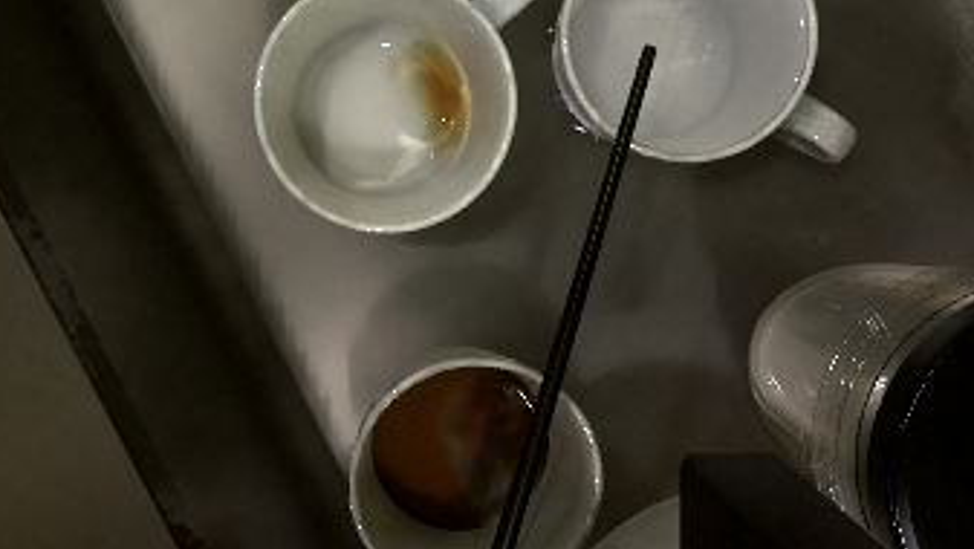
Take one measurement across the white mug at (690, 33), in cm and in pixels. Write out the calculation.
True span ≈ 9.2 cm
Edge pixels: (549, 33), (817, 33)
Apparent span = 817 − 549 = 268 px
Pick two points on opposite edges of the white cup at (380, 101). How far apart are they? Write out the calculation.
True span ≈ 9.0 cm
Edge pixels: (254, 106), (517, 96)
Apparent span = √((517 − 254)² + (106 − 96)²) = 263 px
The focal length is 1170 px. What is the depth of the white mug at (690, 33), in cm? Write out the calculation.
Depth = focal length × true span / apparent span = 1170 × 9.2 / 268 = 40.2 cm
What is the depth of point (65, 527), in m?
0.298
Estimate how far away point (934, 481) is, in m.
0.274
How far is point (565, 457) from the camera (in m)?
0.446
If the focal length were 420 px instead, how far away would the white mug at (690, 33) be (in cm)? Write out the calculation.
Depth = focal length × true span / apparent span = 420 × 9.2 / 268 = 14.4 cm
